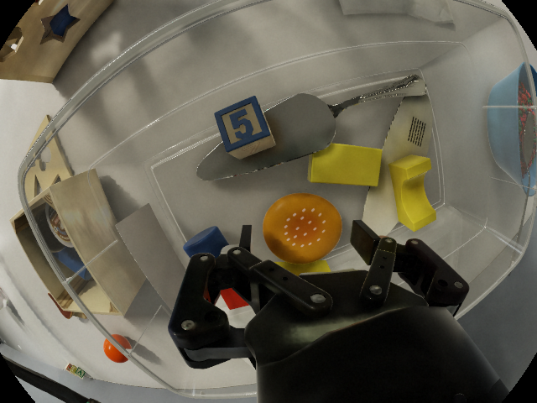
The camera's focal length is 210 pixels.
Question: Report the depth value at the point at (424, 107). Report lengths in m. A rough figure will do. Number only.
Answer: 0.15

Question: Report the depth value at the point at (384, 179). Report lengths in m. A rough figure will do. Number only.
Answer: 0.17

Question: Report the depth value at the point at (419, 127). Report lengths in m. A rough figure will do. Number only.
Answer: 0.16

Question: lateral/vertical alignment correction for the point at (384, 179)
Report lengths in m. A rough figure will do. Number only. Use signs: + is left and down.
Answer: [-0.08, -0.04]

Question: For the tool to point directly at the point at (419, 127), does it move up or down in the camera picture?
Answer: up

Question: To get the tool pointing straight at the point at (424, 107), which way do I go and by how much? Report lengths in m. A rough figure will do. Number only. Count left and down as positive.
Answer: [-0.12, -0.11]

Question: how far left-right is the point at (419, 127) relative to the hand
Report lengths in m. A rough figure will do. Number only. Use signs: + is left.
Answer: -0.11

